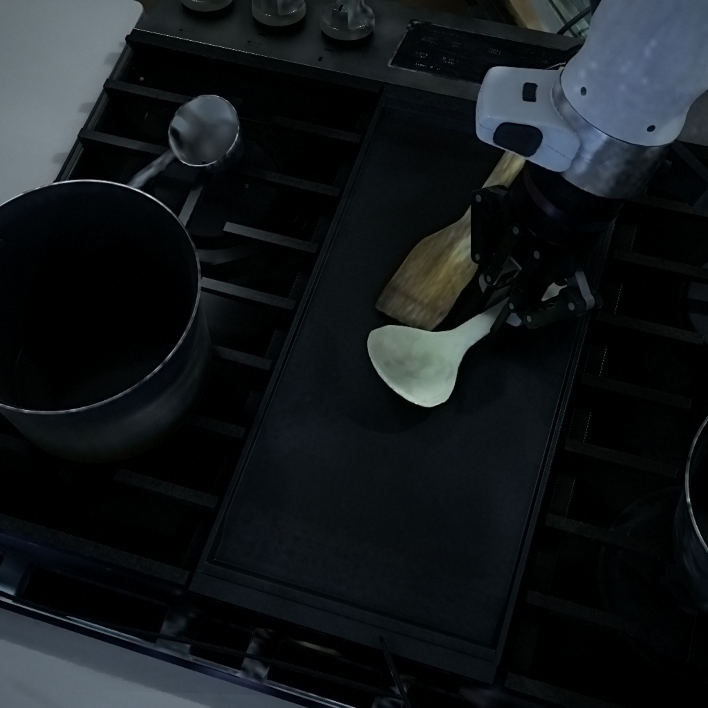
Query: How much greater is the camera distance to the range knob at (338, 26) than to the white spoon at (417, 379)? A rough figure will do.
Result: approx. 0.18 m
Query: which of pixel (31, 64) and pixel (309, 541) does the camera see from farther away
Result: pixel (31, 64)
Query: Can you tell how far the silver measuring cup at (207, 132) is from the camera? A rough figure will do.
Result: approx. 1.03 m
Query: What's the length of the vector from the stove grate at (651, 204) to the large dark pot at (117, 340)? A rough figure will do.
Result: approx. 0.46 m
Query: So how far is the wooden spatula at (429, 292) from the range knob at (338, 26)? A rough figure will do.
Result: approx. 0.31 m
